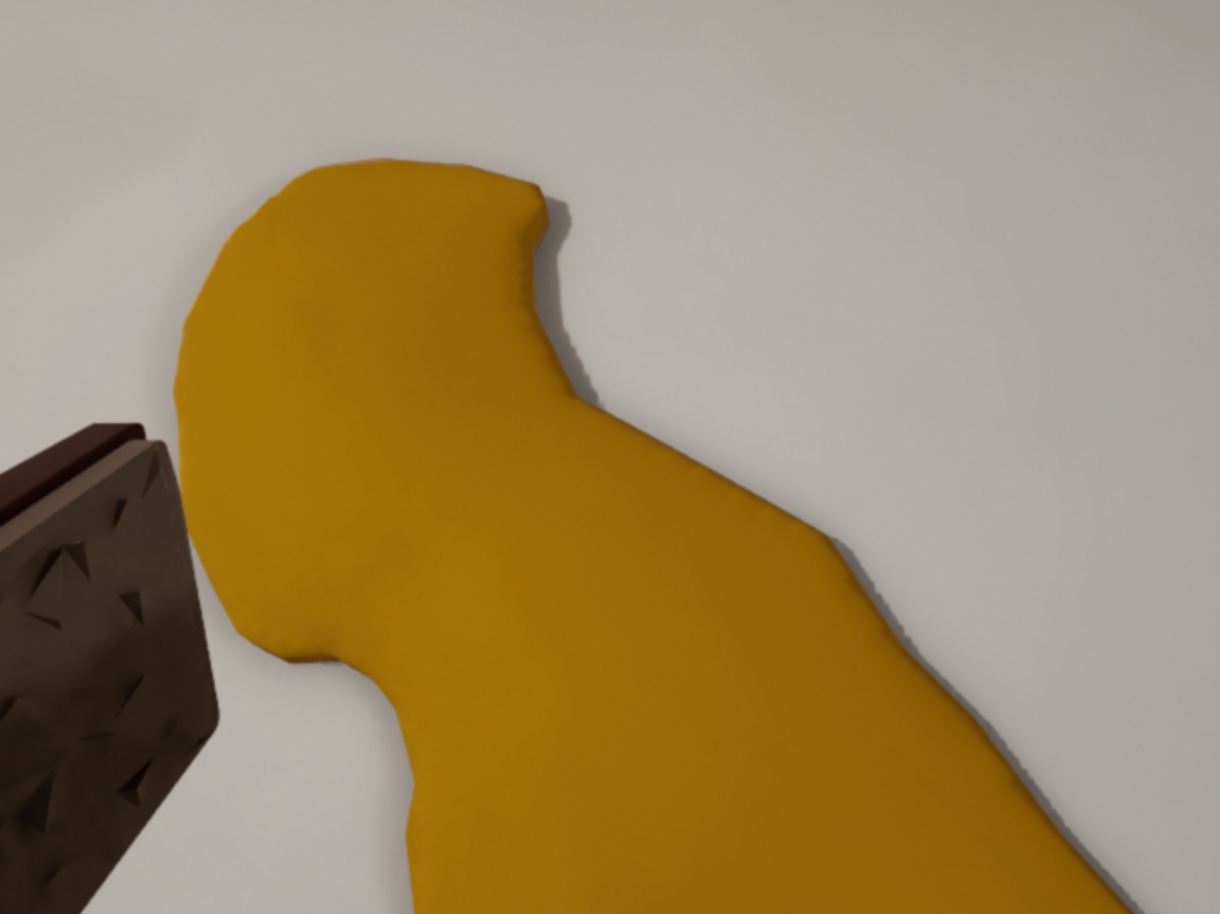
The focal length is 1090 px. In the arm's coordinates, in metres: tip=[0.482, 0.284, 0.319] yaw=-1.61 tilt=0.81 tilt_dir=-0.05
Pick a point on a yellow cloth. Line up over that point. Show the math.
Yellow cloth: at (651, 864)
Going straight down, the gripper lands at: (726, 880)
Gap right in the picture ≈ -0.019 m
Gap up in the picture ≈ 0.004 m
Picture right, in the arm's axes = (cos(yaw), sin(yaw)) = (cos(-1.61), sin(-1.61)) = (-0.039, -0.999)
Picture up, in the arm's axes = (-sin(yaw), cos(yaw)) = (0.999, -0.039)
Move = gap right × picture right + gap up × picture up = -0.019 × (-0.039, -0.999) + 0.004 × (0.999, -0.039) = (0.005, 0.019) m
Goal = tip + move = (0.482, 0.284) + (0.005, 0.019) = (0.487, 0.303) m
Distance to move = √(0.005² + 0.019²) = 0.01965 m
Lined up before moving (within 0.02 m)? 0.01965 < 0.02, so yes
